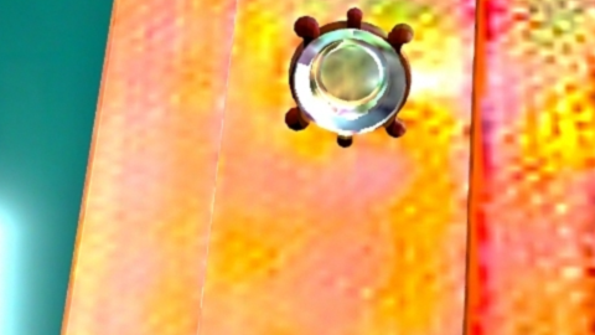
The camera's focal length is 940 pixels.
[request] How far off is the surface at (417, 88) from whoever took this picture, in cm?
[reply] 11 cm
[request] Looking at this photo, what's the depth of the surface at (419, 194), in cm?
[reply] 11 cm
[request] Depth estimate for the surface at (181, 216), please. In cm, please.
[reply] 11 cm
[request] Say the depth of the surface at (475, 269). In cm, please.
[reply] 11 cm
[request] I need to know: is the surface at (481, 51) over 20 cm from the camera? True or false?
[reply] False
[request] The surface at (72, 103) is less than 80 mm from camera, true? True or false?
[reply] False
